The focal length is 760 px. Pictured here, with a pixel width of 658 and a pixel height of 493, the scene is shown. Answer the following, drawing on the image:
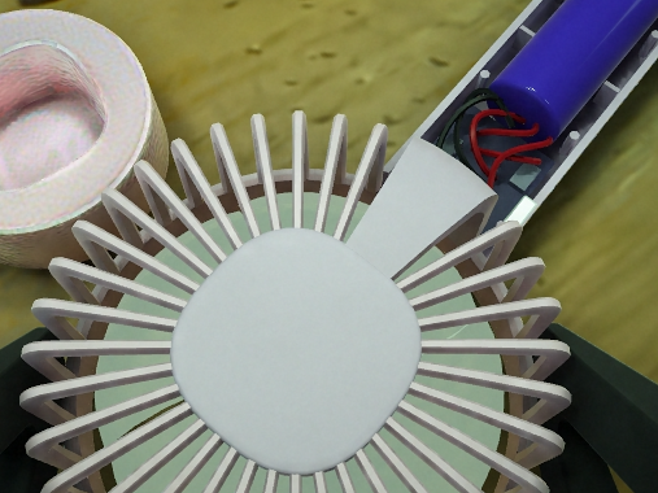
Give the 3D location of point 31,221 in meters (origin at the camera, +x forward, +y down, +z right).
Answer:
(0.119, -0.004, -0.046)

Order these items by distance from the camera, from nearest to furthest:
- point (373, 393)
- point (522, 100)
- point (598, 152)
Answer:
1. point (373, 393)
2. point (522, 100)
3. point (598, 152)

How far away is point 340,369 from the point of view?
89mm

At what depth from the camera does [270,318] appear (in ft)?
0.30

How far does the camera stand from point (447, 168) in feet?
0.33

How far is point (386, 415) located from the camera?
3.45 inches

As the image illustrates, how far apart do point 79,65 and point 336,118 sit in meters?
0.05

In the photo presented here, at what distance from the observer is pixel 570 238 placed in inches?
5.50

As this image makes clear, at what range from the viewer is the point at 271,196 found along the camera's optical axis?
0.10 metres

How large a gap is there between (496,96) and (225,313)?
62 mm

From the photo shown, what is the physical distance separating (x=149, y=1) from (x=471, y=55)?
0.217 ft

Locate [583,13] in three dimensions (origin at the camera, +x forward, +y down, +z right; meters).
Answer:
(0.125, -0.038, 0.042)

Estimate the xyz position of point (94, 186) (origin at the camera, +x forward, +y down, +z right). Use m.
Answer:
(0.121, -0.010, -0.037)

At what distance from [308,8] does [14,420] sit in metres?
0.10

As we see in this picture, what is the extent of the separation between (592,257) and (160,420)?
0.283 feet

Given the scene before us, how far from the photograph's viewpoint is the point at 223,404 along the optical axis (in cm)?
8.8

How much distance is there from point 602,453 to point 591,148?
72mm

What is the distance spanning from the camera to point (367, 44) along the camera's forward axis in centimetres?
15.3

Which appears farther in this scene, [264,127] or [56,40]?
[56,40]

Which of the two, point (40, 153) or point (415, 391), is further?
point (40, 153)

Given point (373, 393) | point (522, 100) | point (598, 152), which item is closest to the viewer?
point (373, 393)

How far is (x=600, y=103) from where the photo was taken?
13.2 cm

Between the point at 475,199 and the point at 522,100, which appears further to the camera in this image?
the point at 522,100
